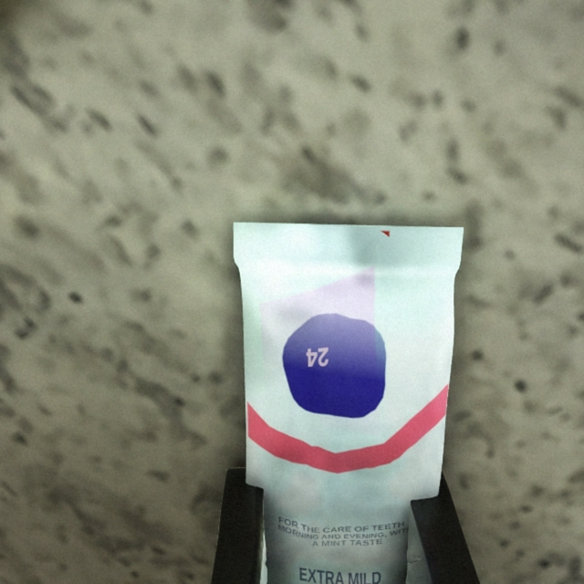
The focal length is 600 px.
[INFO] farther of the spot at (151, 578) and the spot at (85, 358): the spot at (151, 578)
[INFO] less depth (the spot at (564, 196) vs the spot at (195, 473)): the spot at (564, 196)
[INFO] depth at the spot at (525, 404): 11.2 cm
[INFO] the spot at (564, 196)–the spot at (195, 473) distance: 8.4 cm
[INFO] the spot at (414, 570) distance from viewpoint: 9.6 cm
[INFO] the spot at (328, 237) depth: 9.2 cm
